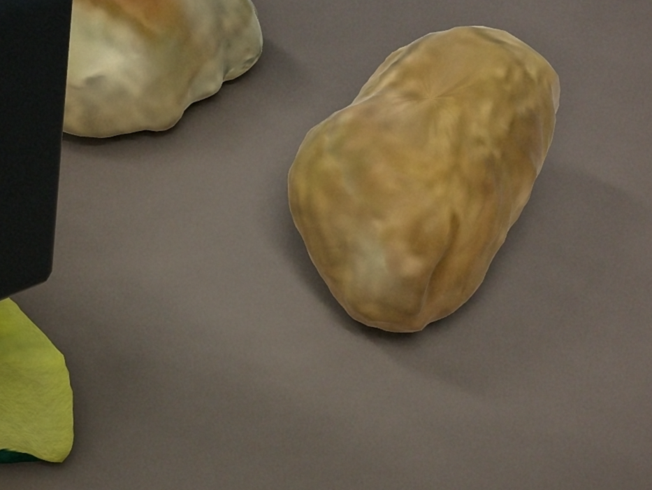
- Work out how far the point at (354,164) is from the camera's viewpoint.
Options: 10.6 centimetres | 17.4 centimetres | 28.6 centimetres
- 28.6 centimetres
- From the point at (330,392), how far is the point at (354,164)?
Options: 2.8 centimetres | 4.9 centimetres
- 4.9 centimetres
- Depth estimate for the point at (135,71), please.
Options: 160.7 centimetres | 95.7 centimetres | 34.0 centimetres | 57.0 centimetres
- 34.0 centimetres
- Estimate the distance between the camera and the point at (26,421).
Options: 13.6 centimetres | 26.0 centimetres
- 26.0 centimetres
